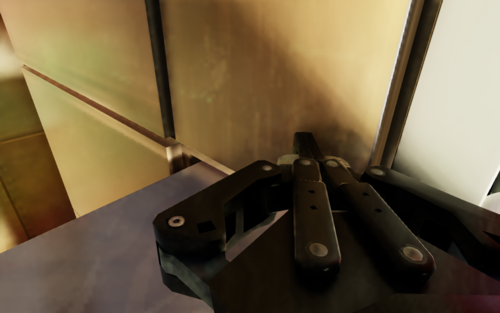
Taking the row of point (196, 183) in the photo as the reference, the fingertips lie above it.
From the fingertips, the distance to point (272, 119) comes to 1.2 in.
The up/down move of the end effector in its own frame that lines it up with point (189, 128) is 1.0 in down.
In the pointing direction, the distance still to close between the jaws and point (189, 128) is 3.7 in.
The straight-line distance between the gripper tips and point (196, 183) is 5.1 in.
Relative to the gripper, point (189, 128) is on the left.
